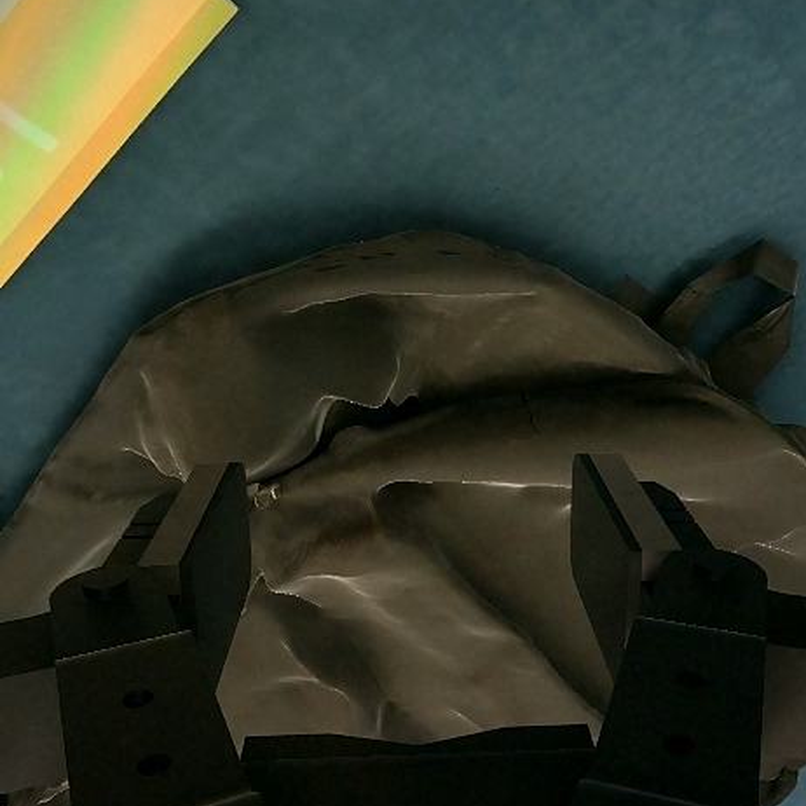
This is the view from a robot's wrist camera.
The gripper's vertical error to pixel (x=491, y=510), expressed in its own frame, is 10 centimetres down.
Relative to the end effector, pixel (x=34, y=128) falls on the left.
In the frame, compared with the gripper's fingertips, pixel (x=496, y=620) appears lower.
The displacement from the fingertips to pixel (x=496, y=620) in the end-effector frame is 4 centimetres right, 14 centimetres down and 21 centimetres forward.
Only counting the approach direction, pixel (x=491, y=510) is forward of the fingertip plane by 23 centimetres.
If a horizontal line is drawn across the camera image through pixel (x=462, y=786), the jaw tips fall above it.
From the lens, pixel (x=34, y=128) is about 31 centimetres away.
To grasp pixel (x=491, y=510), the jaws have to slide right.
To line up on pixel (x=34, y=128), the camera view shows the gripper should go up.
